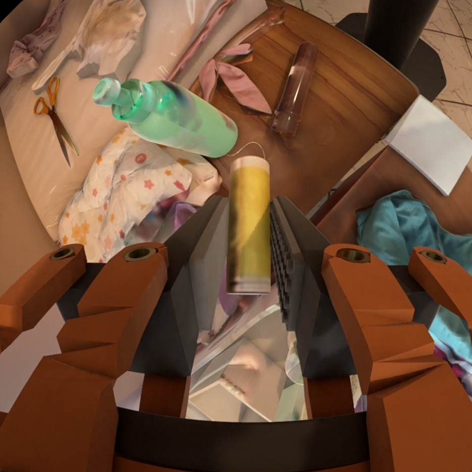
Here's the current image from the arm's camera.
sideways move to the beige box at <246, 396> = 0.008 m to the left.
the cream cloth at <98, 41> lateral displacement from the fingertips = 0.218 m to the left.
the green bottle at <204, 126> L/R of the fingertips = Left.
the dark brown tube at <289, 99> in-plane fingertip correction = 0.041 m to the right; 0.089 m up.
the cream cloth at <98, 41> camera range = 0.185 m.
